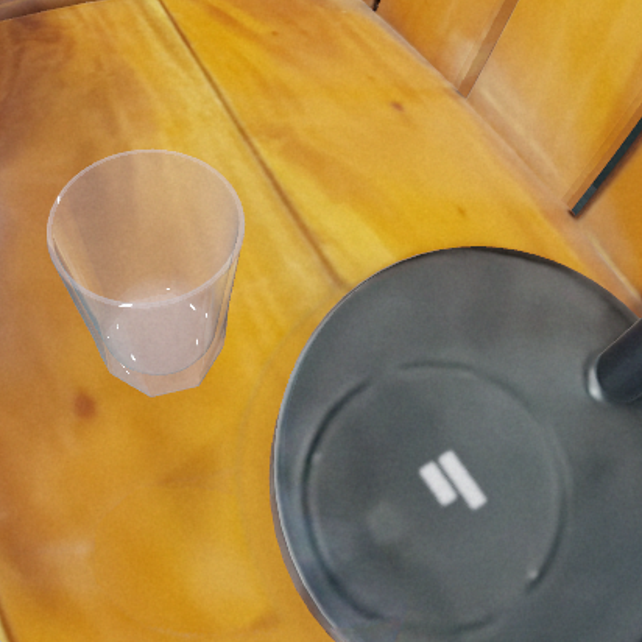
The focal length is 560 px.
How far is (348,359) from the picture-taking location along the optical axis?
17.9 centimetres

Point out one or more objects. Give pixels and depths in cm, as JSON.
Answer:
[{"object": "black round stand", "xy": [485, 572], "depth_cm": 14.5}]

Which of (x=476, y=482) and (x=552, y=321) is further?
(x=552, y=321)

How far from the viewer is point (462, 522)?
15.3 cm

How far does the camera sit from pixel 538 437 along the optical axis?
0.171m

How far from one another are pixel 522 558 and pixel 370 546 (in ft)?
0.148

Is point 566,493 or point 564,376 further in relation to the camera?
point 564,376

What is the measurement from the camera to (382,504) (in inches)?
6.03

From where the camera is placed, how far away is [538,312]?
201 mm

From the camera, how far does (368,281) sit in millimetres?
200

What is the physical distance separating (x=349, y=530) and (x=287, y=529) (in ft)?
0.055

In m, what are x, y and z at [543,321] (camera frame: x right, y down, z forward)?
(0.082, 0.002, 0.199)

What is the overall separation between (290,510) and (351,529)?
17 mm

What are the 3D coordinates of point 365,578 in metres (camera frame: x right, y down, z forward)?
(0.012, 0.069, 0.141)

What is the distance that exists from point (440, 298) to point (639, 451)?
0.300 feet

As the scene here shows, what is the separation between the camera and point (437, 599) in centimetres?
14.0

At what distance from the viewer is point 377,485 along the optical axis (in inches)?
6.15

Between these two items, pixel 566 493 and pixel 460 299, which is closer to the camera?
pixel 566 493
